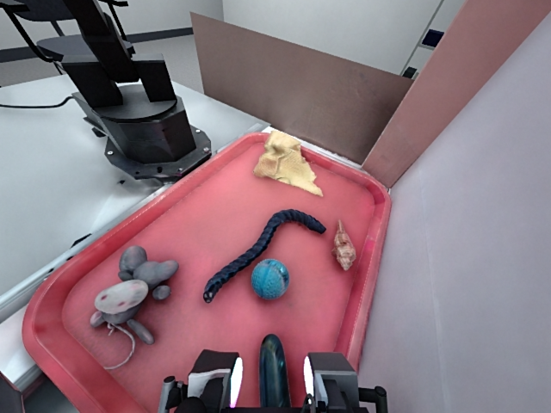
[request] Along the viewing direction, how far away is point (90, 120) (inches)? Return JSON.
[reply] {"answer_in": 13.0}
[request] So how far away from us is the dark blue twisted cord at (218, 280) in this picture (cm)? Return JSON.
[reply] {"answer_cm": 19.2}
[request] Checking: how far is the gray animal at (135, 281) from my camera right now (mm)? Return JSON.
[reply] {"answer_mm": 169}
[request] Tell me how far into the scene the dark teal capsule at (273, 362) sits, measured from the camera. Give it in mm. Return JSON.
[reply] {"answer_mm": 155}
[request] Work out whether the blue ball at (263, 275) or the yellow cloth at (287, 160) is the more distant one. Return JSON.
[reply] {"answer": "yellow cloth"}
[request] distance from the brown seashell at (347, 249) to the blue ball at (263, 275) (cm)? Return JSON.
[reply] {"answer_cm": 10.7}
